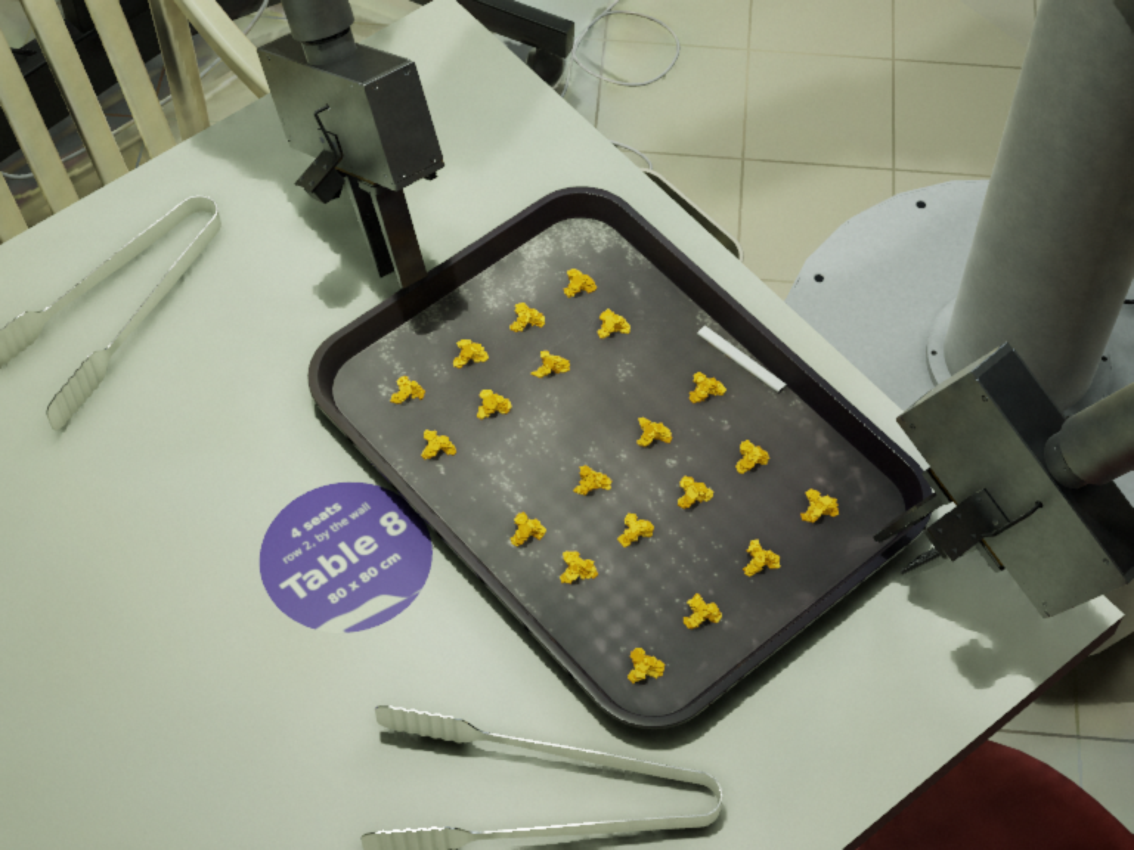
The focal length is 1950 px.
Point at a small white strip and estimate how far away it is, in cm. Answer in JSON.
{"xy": [775, 385], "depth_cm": 148.5}
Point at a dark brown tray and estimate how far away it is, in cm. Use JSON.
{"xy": [867, 481], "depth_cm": 144.4}
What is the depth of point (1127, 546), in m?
1.23
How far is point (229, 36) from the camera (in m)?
1.89
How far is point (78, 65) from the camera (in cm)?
194.2
